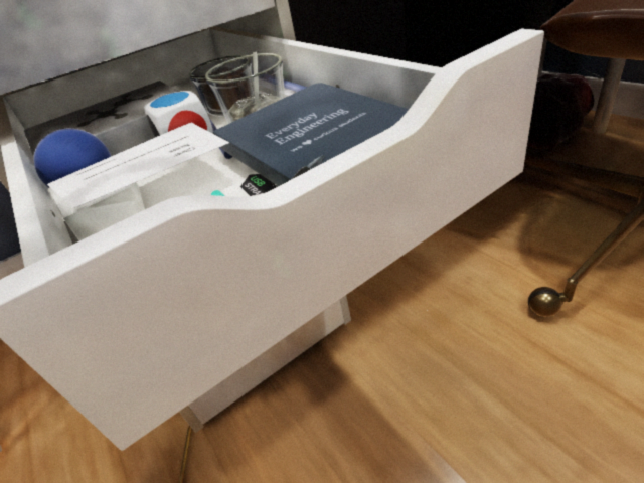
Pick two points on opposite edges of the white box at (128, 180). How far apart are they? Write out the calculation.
True span ≈ 13.8 cm
Edge pixels: (60, 214), (219, 137)
Apparent span = √((219 − 60)² + (214 − 137)²) = 177 px
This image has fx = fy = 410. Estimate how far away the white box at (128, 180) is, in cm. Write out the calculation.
Distance from the camera = focal length × true span / apparent span = 410 × 13.8 / 177 = 32.0 cm
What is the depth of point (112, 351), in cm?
17.3
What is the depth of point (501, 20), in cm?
112.0
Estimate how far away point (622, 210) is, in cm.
97.5
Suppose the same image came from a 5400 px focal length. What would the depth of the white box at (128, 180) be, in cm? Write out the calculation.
Distance from the camera = focal length × true span / apparent span = 5400 × 13.8 / 177 = 421.0 cm
